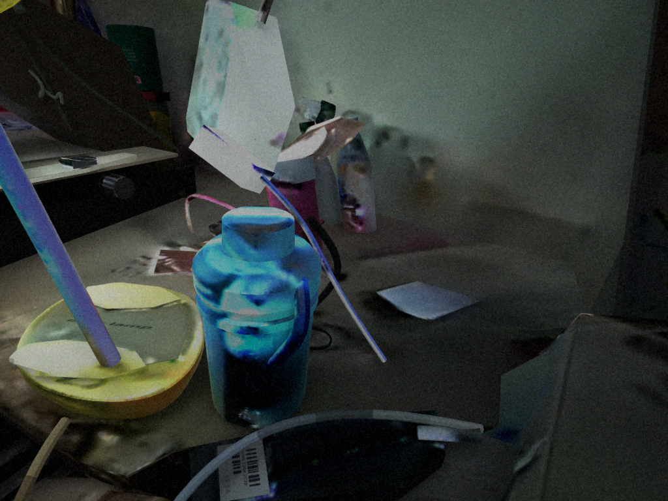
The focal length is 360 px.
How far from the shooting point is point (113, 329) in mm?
306

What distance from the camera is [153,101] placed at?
77.6 centimetres

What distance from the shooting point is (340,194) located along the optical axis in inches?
24.25

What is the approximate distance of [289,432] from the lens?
0.831 ft

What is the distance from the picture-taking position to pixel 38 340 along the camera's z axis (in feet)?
0.95

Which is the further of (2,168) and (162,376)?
(162,376)

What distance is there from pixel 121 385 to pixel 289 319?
0.453ft

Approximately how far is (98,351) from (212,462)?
0.12 metres

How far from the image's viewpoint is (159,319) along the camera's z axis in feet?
1.06

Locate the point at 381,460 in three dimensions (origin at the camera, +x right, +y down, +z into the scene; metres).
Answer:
(0.030, 0.131, 0.225)

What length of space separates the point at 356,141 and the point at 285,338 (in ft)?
1.37

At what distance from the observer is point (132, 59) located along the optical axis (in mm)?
733

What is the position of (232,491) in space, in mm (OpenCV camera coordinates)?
(-62, 148, 221)

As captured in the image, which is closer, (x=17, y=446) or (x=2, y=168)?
(x=2, y=168)

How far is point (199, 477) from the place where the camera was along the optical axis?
0.21 metres

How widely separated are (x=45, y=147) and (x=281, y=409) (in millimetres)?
546

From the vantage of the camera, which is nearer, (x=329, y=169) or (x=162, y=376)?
(x=162, y=376)
